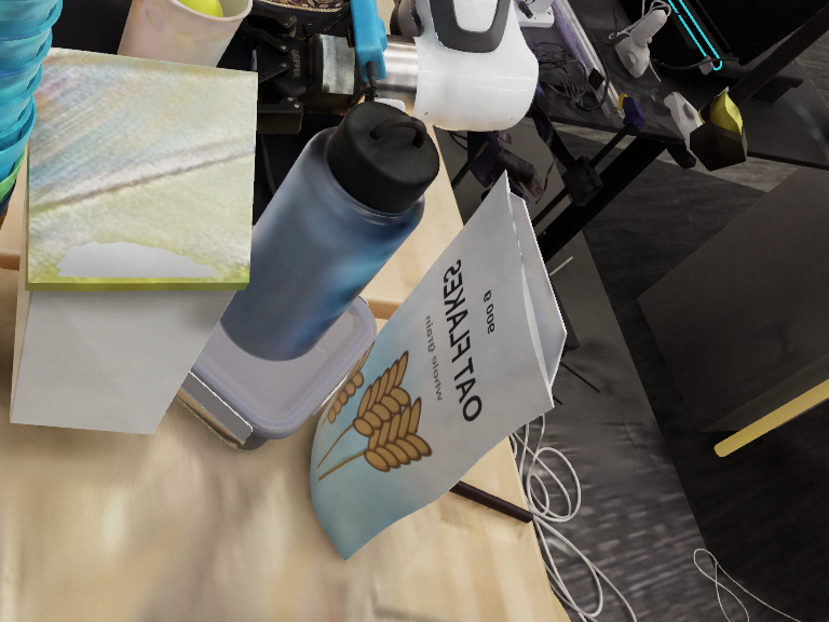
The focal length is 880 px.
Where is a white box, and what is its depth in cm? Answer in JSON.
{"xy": [143, 229], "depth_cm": 46.9}
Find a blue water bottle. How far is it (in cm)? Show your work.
Position in the image: (323, 239)
Edges: (261, 216), (360, 293)
Span in the image = √((360 - 261)² + (293 - 216)²) = 125 px
Physical span ≈ 8.6 cm
Depth = focal length · physical span / span in the image = 880 · 8.6 / 125 = 60.5 cm
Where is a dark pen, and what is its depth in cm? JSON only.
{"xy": [460, 488], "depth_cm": 75.4}
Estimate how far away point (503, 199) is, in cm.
56.9
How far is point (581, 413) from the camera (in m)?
2.399
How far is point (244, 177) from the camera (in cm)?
51.6
